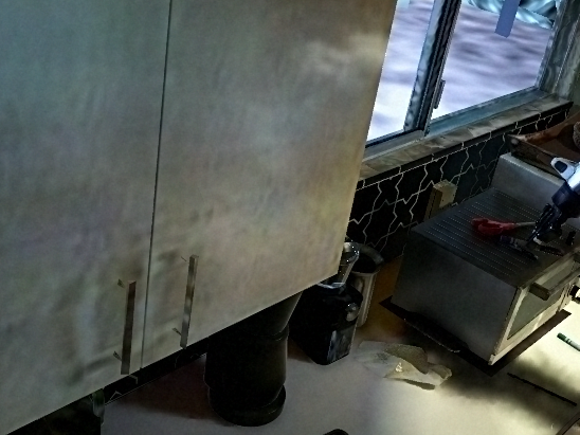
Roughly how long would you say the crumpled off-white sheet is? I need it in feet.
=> 0.8 feet.
